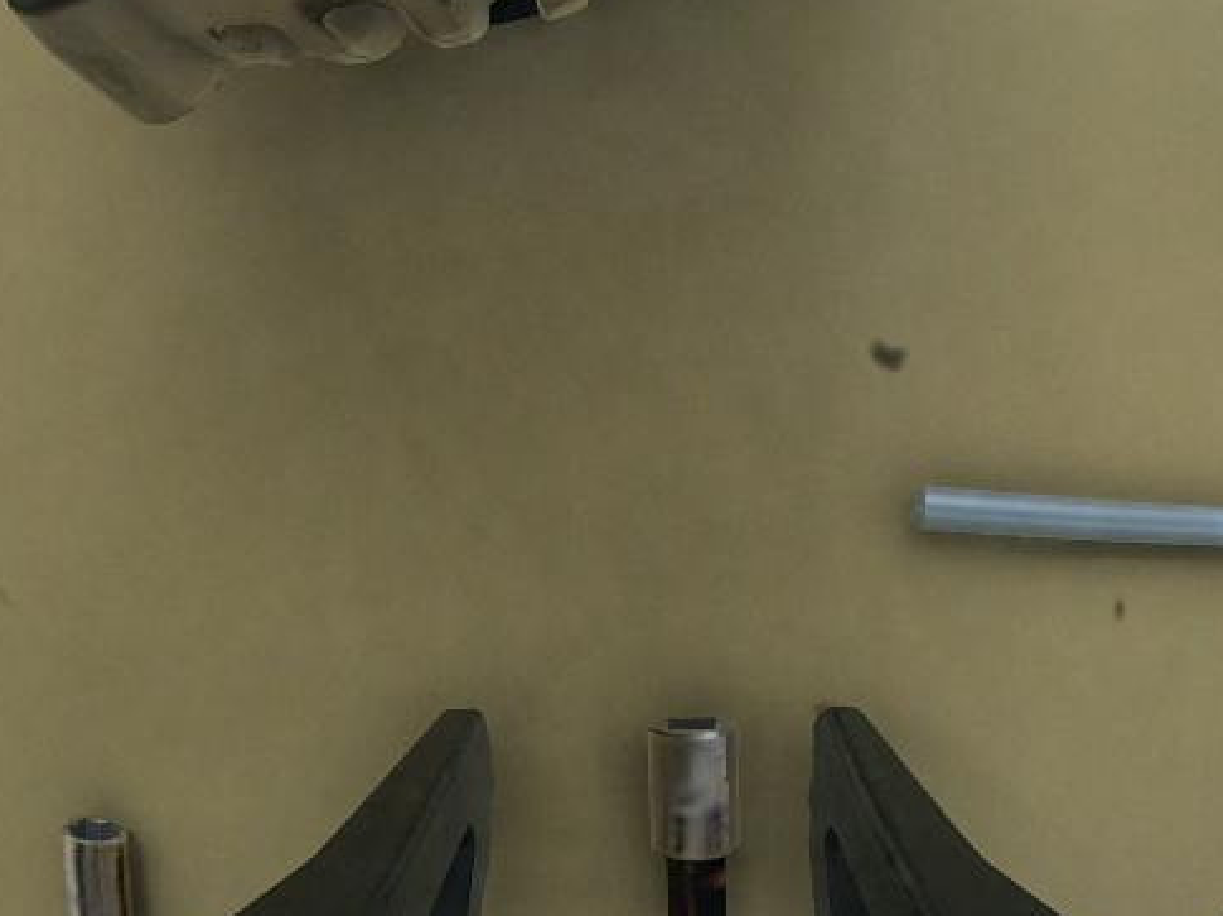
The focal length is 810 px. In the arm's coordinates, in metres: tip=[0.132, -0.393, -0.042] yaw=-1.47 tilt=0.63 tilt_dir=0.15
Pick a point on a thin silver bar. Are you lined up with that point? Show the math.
Thin silver bar: pixel (1075, 510)
Where the gripper would land if it went straight down: (651, 732)
Offset right in the picture ≈ 0.061 m
Offset up in the picture ≈ 0.029 m
Picture right, in the arm's axes = (cos(yaw), sin(yaw)) = (cos(-1.47), sin(-1.47)) = (0.101, -0.995)
Picture up, in the arm's axes = (-sin(yaw), cos(yaw)) = (0.995, 0.101)
Move = offset right · picture right + offset up · picture up = 0.061 · (0.101, -0.995) + 0.029 · (0.995, 0.101) = (0.035, -0.058) m
Target = tip + move = (0.132, -0.393) + (0.035, -0.058) = (0.167, -0.451) m
Length of the move = √(0.035² + (-0.058)²) = 0.068 m
Lined up (within 0.02 m)? 0.068 ≥ 0.02, so no
